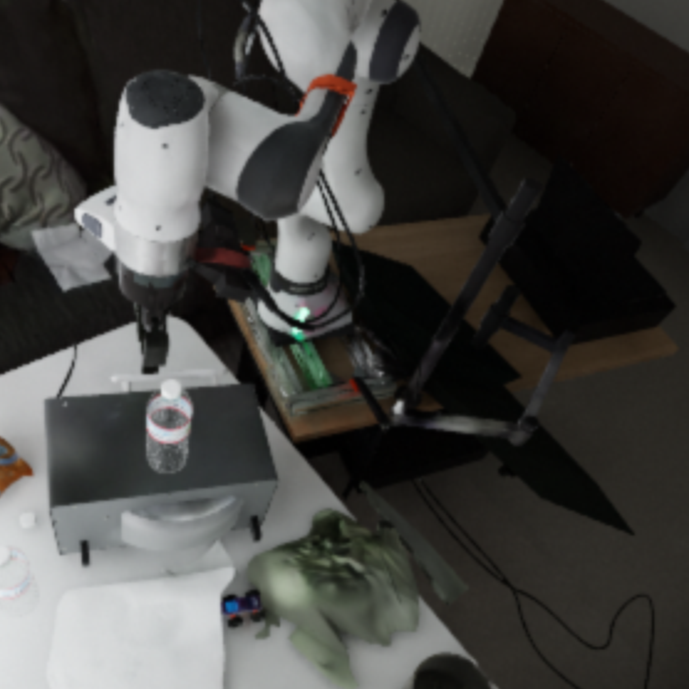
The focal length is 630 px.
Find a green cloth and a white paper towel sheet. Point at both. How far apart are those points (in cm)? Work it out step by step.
Green cloth: at (363, 568), depth ≈ 115.0 cm
White paper towel sheet: at (135, 635), depth ≈ 105.0 cm
Offset across the image ≈ 39.8 cm
Depth offset = 115.0 - 105.0 = 10.0 cm
Straight-line distance = √(offset across the image² + depth offset²) = √(39.8² + 10.0²) = 41.0 cm
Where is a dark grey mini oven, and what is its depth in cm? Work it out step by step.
Pixel: (236, 464)
Edges: (47, 478), (269, 446)
Span in the image = √((269 - 47)² + (478 - 446)²) = 224 px
True span ≈ 35.4 cm
Distance from the camera = focal length · true span / span in the image = 630 · 35.4 / 224 = 99.6 cm
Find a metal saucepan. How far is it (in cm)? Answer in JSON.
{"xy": [444, 667], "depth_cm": 109.8}
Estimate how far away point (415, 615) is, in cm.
115.7
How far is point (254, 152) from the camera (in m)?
0.61
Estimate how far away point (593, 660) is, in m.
2.00
